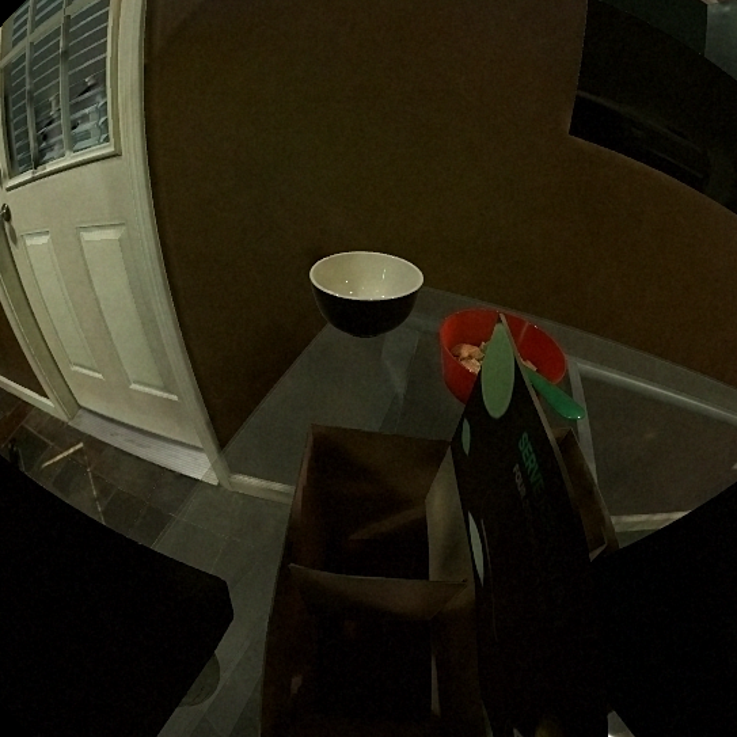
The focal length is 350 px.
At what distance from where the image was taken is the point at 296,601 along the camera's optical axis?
10.5 cm

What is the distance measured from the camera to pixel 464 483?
0.339 feet

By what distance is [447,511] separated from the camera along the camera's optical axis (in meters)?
0.121

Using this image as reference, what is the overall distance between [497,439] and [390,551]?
148mm

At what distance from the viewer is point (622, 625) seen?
1.43 inches

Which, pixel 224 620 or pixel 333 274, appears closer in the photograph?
pixel 224 620

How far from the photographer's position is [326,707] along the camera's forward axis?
0.385 ft

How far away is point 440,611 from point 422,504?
0.060 meters

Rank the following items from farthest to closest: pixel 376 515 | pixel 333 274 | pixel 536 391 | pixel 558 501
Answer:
pixel 333 274 → pixel 536 391 → pixel 376 515 → pixel 558 501

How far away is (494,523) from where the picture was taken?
77mm

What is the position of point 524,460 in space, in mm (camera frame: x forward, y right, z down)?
(66, 32, 19)

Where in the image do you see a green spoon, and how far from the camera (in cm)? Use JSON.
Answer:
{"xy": [557, 398], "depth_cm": 22.7}

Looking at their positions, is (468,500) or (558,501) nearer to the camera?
(558,501)

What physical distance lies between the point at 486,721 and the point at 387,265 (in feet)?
1.292

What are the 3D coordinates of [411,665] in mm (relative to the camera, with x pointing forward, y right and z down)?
(140, 21, 159)

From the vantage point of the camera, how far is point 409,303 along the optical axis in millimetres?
325

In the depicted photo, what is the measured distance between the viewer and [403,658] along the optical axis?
143 mm
